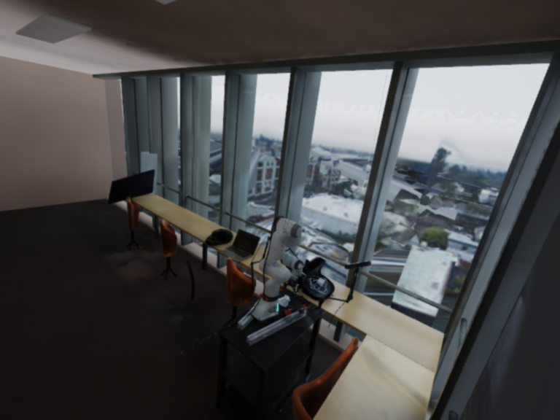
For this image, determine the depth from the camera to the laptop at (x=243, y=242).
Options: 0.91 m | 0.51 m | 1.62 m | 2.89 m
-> 2.89 m
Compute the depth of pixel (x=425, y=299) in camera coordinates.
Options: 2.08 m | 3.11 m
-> 2.08 m
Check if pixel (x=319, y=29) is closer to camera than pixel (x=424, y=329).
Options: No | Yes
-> Yes
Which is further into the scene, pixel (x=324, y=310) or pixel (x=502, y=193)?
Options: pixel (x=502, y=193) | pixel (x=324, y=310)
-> pixel (x=324, y=310)
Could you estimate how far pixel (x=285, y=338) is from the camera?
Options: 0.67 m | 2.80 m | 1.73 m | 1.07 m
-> 1.73 m
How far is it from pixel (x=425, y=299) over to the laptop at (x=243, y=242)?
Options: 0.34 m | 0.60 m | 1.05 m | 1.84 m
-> 1.84 m
